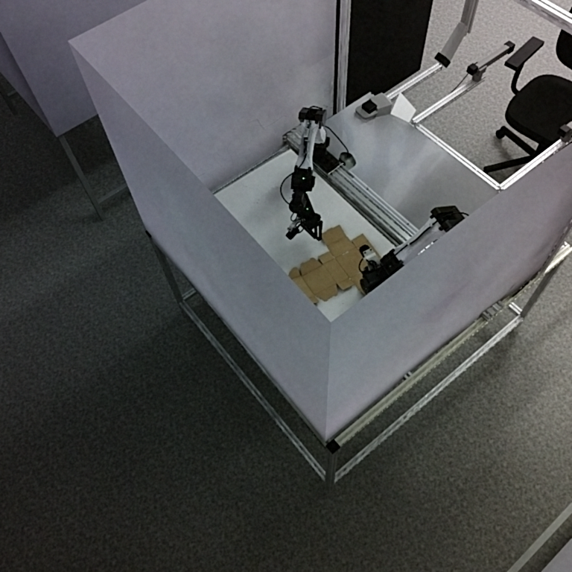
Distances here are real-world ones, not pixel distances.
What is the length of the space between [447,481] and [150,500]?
4.430 feet

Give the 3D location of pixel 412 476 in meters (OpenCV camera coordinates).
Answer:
(0.577, 0.864, 2.650)

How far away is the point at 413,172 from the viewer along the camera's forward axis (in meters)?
2.53

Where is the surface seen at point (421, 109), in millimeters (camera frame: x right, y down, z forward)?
(879, -1150, 3795)

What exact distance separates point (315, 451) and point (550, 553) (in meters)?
1.08

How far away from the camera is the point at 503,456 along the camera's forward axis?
105.33 inches

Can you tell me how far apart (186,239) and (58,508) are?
1.54 m

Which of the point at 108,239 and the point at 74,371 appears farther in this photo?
the point at 108,239

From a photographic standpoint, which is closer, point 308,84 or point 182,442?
point 308,84

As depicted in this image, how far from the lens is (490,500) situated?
8.476 ft

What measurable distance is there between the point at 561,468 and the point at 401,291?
70.90 inches

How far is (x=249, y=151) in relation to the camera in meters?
2.57

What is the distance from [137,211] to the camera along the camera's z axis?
347.7 centimetres

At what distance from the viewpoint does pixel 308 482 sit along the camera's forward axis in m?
2.66

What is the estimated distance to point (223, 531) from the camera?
8.431ft

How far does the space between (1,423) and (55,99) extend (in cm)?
157.9

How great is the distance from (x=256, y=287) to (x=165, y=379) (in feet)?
5.13

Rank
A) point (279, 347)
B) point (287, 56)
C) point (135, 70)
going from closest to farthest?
point (279, 347)
point (135, 70)
point (287, 56)

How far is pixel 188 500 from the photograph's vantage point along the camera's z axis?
103.96 inches

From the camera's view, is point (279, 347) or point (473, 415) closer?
point (279, 347)

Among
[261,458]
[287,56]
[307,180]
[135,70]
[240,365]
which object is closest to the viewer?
[135,70]

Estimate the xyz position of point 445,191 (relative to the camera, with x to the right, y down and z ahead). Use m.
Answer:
(0.674, -0.399, 2.473)

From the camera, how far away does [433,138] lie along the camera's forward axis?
2.62 metres
